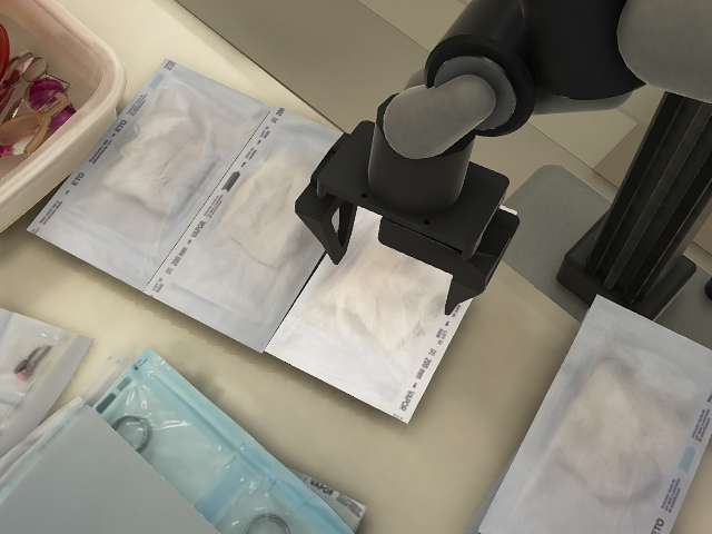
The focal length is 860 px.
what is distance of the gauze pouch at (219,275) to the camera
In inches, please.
23.9
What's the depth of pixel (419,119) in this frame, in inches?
17.0
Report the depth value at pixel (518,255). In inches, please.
54.4
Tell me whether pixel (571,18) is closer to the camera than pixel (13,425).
Yes.
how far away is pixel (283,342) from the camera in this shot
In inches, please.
23.0
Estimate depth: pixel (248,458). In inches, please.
21.7
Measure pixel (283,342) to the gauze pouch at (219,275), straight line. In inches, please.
2.7
